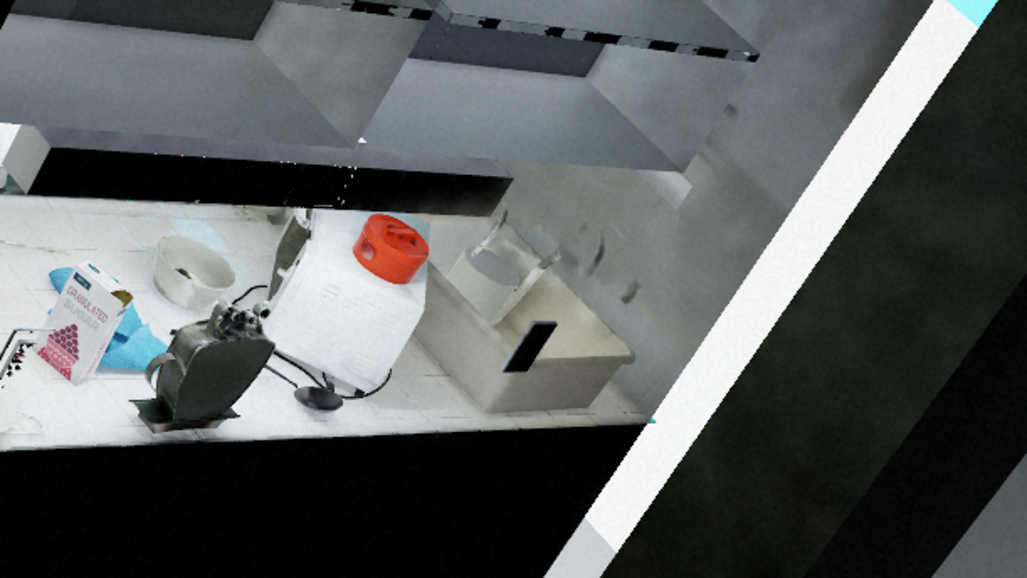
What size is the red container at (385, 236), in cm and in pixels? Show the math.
Actual size ≈ 11.5 cm
Edge pixels: (360, 231), (419, 267)
Size in the image = √((419 − 360)² + (267 − 231)²) = 69 px
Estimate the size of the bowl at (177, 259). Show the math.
Actual size ≈ 13.0 cm
Edge pixels: (156, 254), (223, 294)
Size in the image = √((223 − 156)² + (294 − 254)²) = 78 px
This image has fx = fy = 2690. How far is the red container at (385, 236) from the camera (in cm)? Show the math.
Depth = focal length × actual size ÷ size in the image = 2690 × 11.5 ÷ 69 = 448.3 cm
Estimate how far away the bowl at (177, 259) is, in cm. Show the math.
Depth = focal length × actual size ÷ size in the image = 2690 × 13.0 ÷ 78 = 448.3 cm
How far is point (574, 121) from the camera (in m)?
4.48
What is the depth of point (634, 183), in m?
5.07
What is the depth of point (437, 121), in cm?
418.6
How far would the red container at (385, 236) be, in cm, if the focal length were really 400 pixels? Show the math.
Depth = focal length × actual size ÷ size in the image = 400 × 11.5 ÷ 69 = 66.7 cm
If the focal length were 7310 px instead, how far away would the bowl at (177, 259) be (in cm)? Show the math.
Depth = focal length × actual size ÷ size in the image = 7310 × 13.0 ÷ 78 = 1218.3 cm
